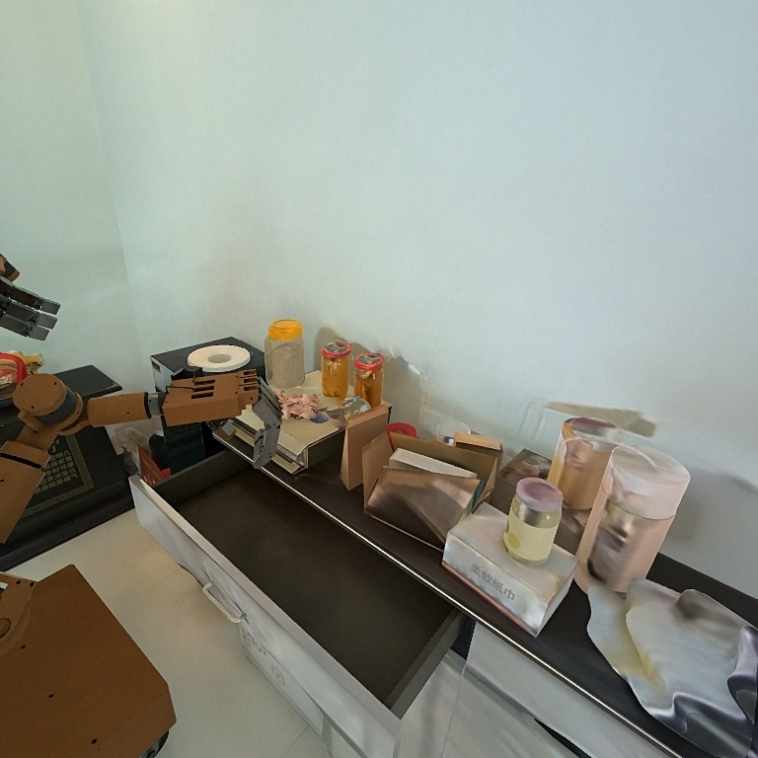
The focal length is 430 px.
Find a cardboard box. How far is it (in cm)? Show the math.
Location: (387, 497)
Edges: (363, 477), (478, 506)
Size in pixels = sqrt((478 - 363)^2 + (506 - 477)^2) = 119 px
Real size: about 22.0 cm
Depth = focal length * real size / size in pixels = 430 * 22.0 / 119 = 79.5 cm
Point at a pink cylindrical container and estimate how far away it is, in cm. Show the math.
Location: (622, 543)
Edges: (620, 443), (638, 577)
Size in pixels = sqrt((638 - 620)^2 + (577 - 443)^2) = 135 px
Real size: about 20.6 cm
Depth = focal length * real size / size in pixels = 430 * 20.6 / 135 = 65.6 cm
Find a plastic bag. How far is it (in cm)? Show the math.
Location: (709, 706)
Edges: (644, 707), (715, 600)
Size in pixels = sqrt((715 - 644)^2 + (707 - 600)^2) = 128 px
Real size: about 17.1 cm
Depth = focal length * real size / size in pixels = 430 * 17.1 / 128 = 57.4 cm
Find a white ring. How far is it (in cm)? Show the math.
Location: (209, 354)
Edges: (187, 358), (249, 358)
Size in pixels = 249 - 187 = 62 px
Real size: about 17.7 cm
Depth = focal length * real size / size in pixels = 430 * 17.7 / 62 = 122.8 cm
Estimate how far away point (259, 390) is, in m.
0.811
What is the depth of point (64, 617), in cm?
122.7
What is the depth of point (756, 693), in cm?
49.9
